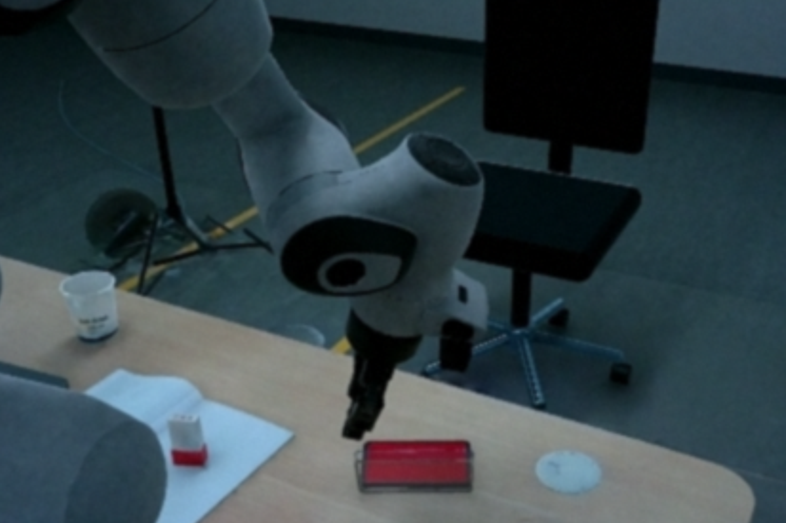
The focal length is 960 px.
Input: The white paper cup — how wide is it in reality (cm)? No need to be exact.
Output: 6 cm
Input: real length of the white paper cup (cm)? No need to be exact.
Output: 11 cm
